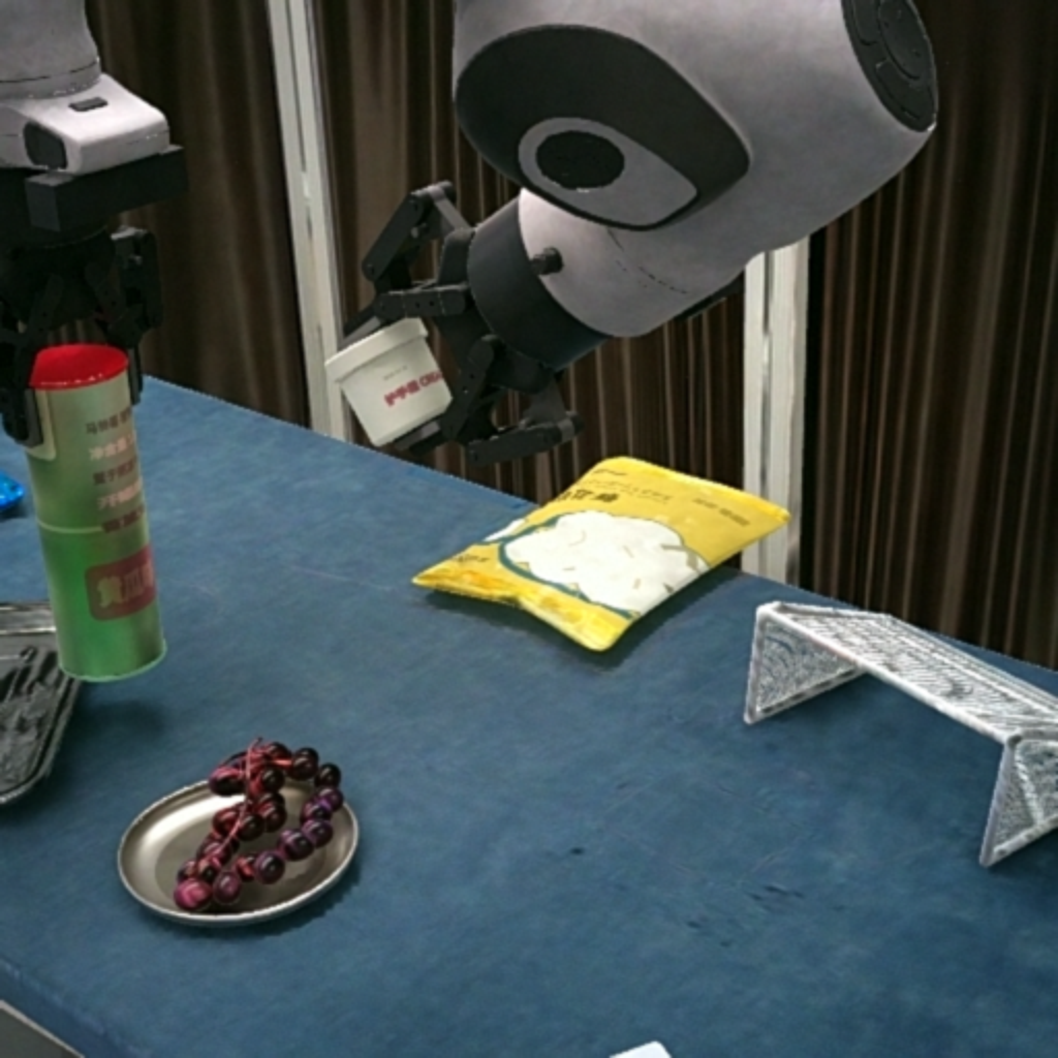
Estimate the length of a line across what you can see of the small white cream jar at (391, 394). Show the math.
Actual span ≈ 4.7 cm
Edges: (355, 413), (440, 370)
Apparent span = √((440 − 355)² + (413 − 370)²) = 95 px
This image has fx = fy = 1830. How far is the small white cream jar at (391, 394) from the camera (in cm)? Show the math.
Depth = focal length × actual span ÷ apparent span = 1830 × 4.7 ÷ 95 = 90.5 cm
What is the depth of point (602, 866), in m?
1.027
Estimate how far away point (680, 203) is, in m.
0.680
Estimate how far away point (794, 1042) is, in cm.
89.5
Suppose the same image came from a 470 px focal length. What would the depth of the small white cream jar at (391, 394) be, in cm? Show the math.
Depth = focal length × actual span ÷ apparent span = 470 × 4.7 ÷ 95 = 23.3 cm
